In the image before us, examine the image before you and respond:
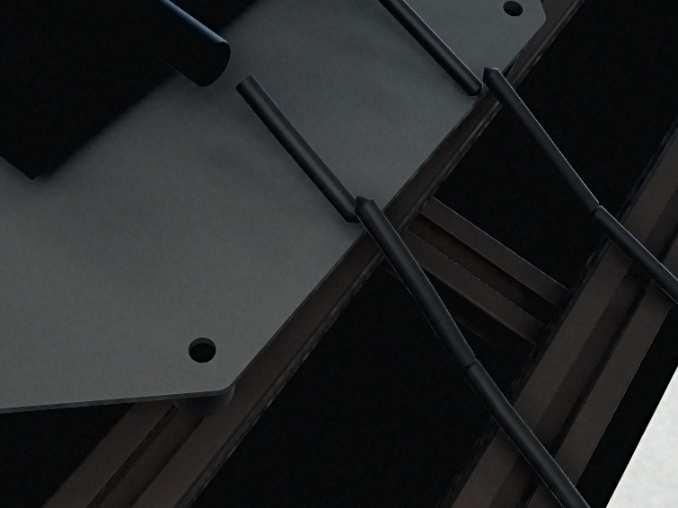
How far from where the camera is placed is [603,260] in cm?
19.7

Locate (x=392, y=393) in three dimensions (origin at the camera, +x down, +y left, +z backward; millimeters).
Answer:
(36, -14, -217)

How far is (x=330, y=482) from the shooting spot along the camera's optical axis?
20.4 centimetres

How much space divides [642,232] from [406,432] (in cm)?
7.7

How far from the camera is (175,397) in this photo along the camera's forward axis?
147 millimetres

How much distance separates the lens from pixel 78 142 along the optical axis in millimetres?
159

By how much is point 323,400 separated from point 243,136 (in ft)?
0.250

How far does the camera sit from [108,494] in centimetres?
16.3

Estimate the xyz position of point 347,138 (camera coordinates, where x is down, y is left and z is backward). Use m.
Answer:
(-0.024, -0.002, -0.173)

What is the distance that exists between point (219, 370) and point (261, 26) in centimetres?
7.9

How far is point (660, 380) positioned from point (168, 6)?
0.547 feet

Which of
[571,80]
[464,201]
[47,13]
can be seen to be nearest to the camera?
[47,13]

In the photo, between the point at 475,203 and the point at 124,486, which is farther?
the point at 475,203

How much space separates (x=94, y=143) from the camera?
6.50 inches

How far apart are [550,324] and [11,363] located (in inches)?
4.87

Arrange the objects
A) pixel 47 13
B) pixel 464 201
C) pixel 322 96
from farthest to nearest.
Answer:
1. pixel 464 201
2. pixel 322 96
3. pixel 47 13

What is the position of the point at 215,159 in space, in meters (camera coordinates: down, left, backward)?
(-0.019, 0.024, -0.167)

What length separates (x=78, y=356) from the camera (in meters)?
0.146

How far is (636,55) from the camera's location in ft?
0.926

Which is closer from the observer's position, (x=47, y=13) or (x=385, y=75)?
(x=47, y=13)

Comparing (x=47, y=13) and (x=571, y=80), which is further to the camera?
(x=571, y=80)

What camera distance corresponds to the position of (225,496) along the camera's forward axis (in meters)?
0.199

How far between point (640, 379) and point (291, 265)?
12.1cm
